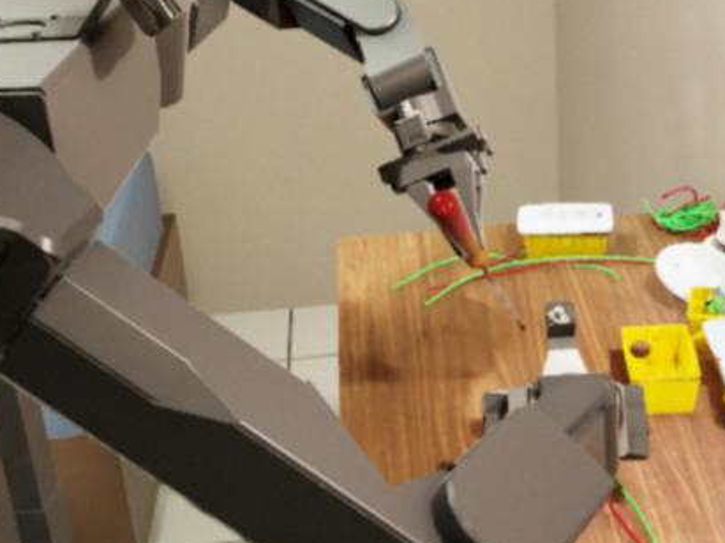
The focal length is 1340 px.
The distance from the camera to the empty yellow wall box located at (x=671, y=365) is 144 centimeters.
From where the picture was taken, the surface at (x=695, y=450) is about 130 centimeters away.
Out of the screwdriver located at (x=455, y=223) and the surface at (x=612, y=101), the one further from the camera is the surface at (x=612, y=101).
The range from the camera to the surface at (x=651, y=254) is 170 centimeters.
The distance from the camera to the surface at (x=660, y=399) is 135 centimeters.
Between the surface at (x=485, y=517) and the surface at (x=528, y=349), the object deeper in the scene is the surface at (x=528, y=349).
